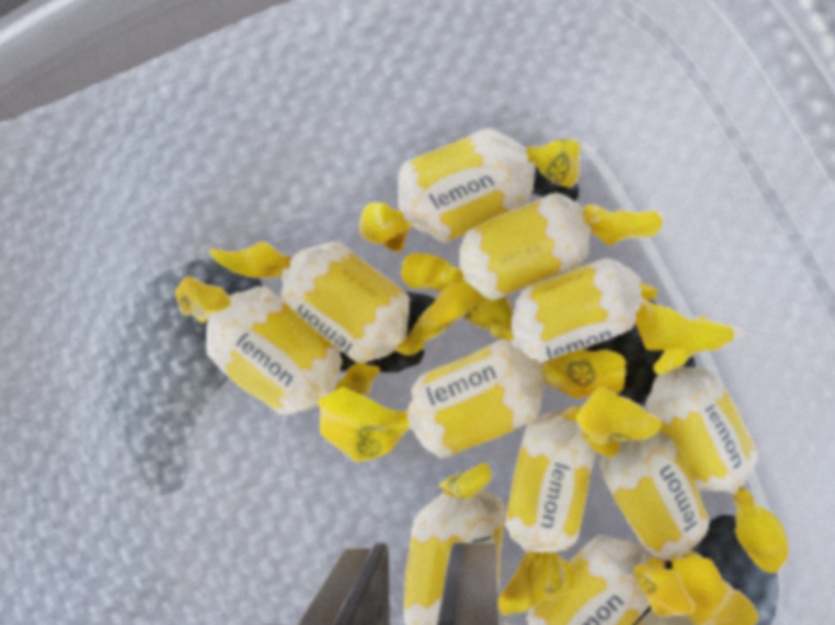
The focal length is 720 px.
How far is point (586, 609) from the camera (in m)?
0.14
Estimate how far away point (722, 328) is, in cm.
13.7
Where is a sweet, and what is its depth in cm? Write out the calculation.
Location: (568, 300)
Edge pixels: (594, 262), (599, 342)
Apparent size = √((599 − 594)² + (342 − 262)²) = 80 px
Real size ≈ 1.6 cm
Distance = focal length × real size / apparent size = 720 × 1.6 / 80 = 14.4 cm
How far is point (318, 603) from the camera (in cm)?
9.1
